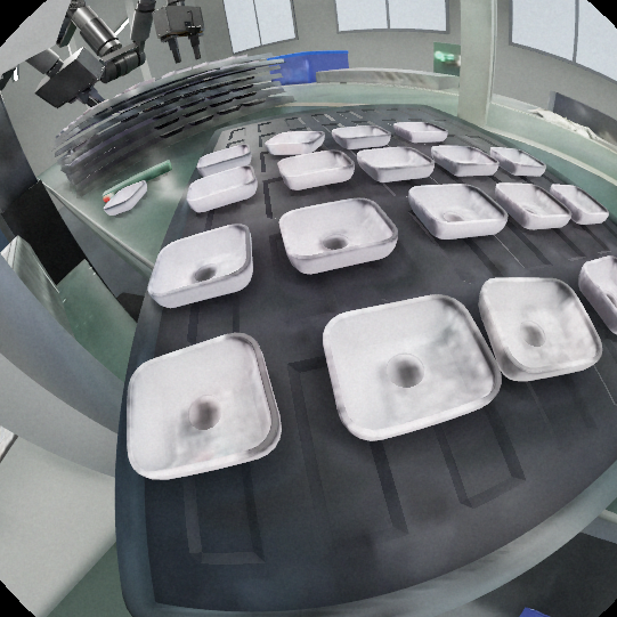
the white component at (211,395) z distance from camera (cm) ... 7.7
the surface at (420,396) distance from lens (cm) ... 6.9
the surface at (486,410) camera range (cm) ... 6.5
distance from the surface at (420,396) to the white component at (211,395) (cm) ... 5.8
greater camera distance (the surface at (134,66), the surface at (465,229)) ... surface at (134,66)
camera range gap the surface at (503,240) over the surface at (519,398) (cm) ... 4.7
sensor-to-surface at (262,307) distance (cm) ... 9.9
